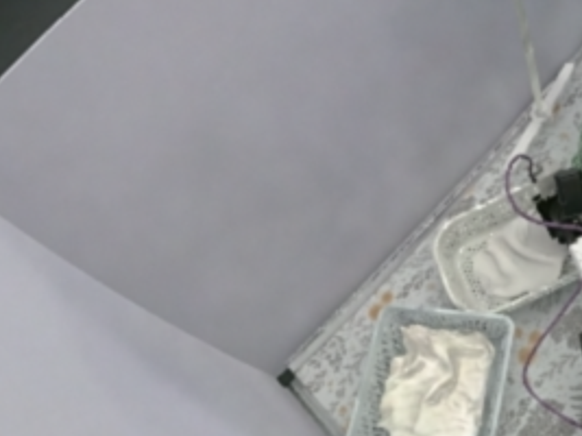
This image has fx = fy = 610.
The camera is separated from the cream cloth at pixel <430, 369> by 46 inches.
Between the white oval basket at pixel <454, 291> and point <38, 64>, the greater distance from the camera belongs to the white oval basket at pixel <454, 291>.
The 3D distance between the white oval basket at pixel <454, 291> and point <232, 380> comes to 19 inches.
The distance of the cream cloth at pixel <430, 369> from point <371, 225> is about 13 inches.
Relative to the camera, point <166, 105> sits at a depth of 34 inches.
